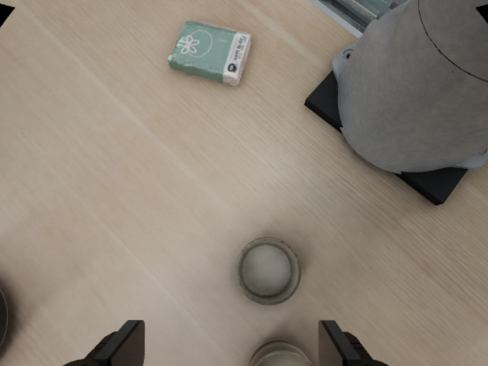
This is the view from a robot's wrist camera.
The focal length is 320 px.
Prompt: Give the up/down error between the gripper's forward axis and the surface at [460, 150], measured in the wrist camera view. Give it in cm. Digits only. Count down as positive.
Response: -10.3

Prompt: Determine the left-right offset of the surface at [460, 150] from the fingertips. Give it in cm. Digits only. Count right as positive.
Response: +19.7

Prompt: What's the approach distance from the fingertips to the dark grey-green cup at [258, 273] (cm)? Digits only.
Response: 15.5

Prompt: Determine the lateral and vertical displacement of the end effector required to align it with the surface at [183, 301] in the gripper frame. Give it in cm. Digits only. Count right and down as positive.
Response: (-5.1, +3.6)

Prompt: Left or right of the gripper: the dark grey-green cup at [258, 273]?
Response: right

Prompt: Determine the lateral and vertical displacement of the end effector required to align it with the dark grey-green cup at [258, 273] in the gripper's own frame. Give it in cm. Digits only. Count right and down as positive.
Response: (+1.9, +1.0)

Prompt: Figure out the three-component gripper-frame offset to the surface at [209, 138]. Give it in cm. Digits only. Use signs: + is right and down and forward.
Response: (-3.2, -12.4, +19.0)

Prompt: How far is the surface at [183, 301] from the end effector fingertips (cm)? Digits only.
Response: 16.6

